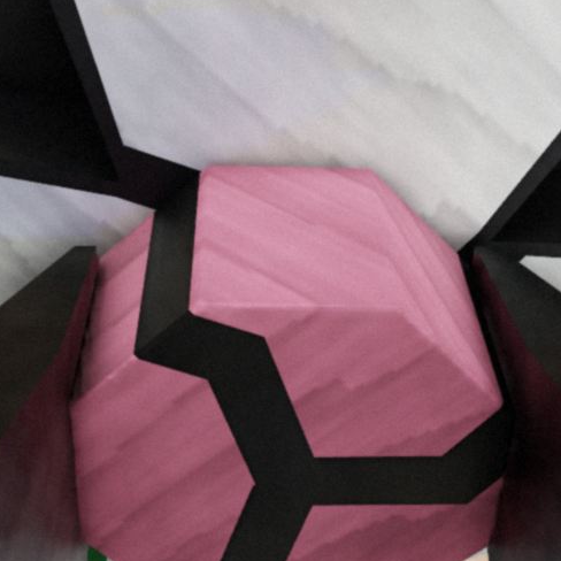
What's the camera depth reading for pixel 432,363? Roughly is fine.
6 centimeters
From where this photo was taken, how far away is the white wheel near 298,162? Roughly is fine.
7 centimeters
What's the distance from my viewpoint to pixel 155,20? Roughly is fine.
6 centimeters
